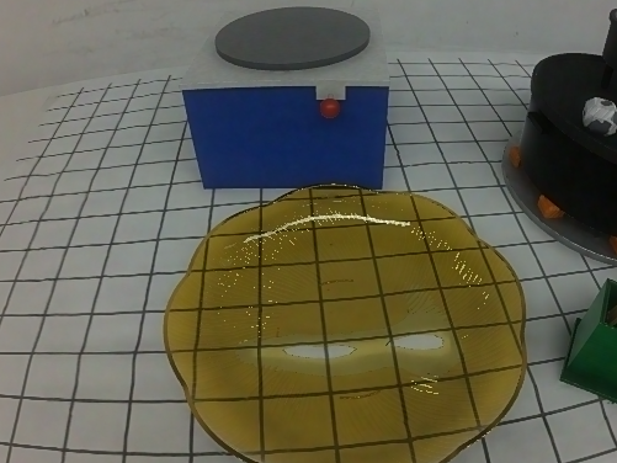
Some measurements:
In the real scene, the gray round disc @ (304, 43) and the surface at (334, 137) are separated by 9.1 cm, point to point.
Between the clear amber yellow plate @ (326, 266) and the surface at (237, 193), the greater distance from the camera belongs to the surface at (237, 193).
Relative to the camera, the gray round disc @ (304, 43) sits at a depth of 41.2 cm.
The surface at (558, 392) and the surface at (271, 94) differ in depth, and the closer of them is the surface at (558, 392).
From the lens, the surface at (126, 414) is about 30.7 cm away.
